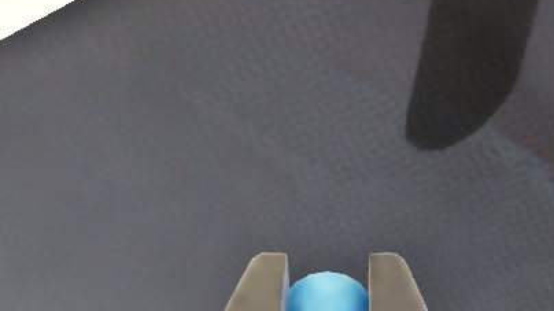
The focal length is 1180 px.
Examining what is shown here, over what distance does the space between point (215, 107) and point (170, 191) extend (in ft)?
0.04

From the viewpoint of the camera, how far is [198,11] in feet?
0.42

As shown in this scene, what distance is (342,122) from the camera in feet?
0.44

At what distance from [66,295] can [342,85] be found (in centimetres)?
4.5

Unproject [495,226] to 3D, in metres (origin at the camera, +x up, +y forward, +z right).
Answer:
(-0.009, 0.141, 0.026)

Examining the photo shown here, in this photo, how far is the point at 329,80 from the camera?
13.1cm

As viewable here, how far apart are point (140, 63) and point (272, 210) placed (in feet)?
0.08

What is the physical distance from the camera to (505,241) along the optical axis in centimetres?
14.2

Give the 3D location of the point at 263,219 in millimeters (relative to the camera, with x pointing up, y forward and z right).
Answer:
(-8, 142, -2)

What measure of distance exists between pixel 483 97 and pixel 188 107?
33 mm

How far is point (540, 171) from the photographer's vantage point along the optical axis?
136 mm

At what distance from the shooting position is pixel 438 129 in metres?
0.13

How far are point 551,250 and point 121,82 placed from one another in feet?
0.18

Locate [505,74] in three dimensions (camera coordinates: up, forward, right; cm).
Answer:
(0.9, 13.0, 2.5)

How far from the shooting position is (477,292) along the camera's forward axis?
0.15 m

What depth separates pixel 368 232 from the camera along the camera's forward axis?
142mm

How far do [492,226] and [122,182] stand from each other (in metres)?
0.04

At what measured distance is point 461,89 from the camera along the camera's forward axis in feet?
0.43
